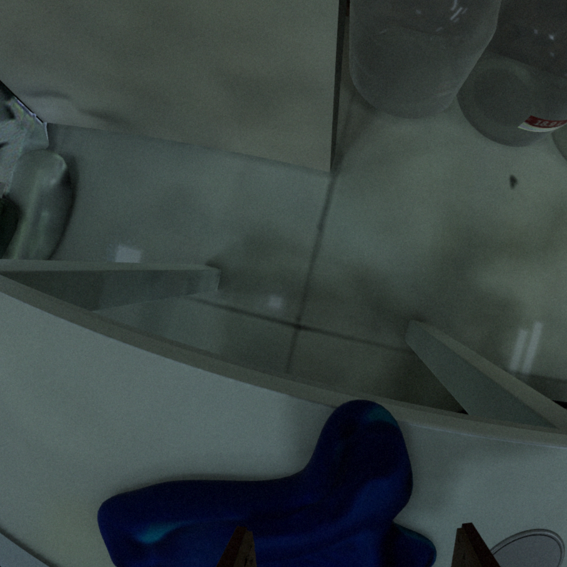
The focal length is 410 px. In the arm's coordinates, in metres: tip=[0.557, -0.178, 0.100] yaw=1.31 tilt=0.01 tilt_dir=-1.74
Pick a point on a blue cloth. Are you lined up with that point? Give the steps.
Blue cloth: at (365, 473)
Where the gripper would land: (352, 474)
Offset right in the image ≈ 0.006 m
Offset up in the image ≈ -0.003 m
Image right, in the arm's axes = (cos(yaw), sin(yaw)) = (cos(1.31), sin(1.31)) = (0.258, 0.966)
Image up, in the arm's axes = (-sin(yaw), cos(yaw)) = (-0.966, 0.258)
Move = offset right · image right + offset up · image up = 0.006 · (0.258, 0.966) + (-0.003) · (-0.966, 0.258) = (0.004, 0.005) m
Target = tip + move = (0.557, -0.178) + (0.004, 0.005) = (0.561, -0.173) m
Distance to move = √(0.004² + 0.005²) = 0.006 m
Lined up (within 0.02 m)? 0.006 < 0.02, so yes
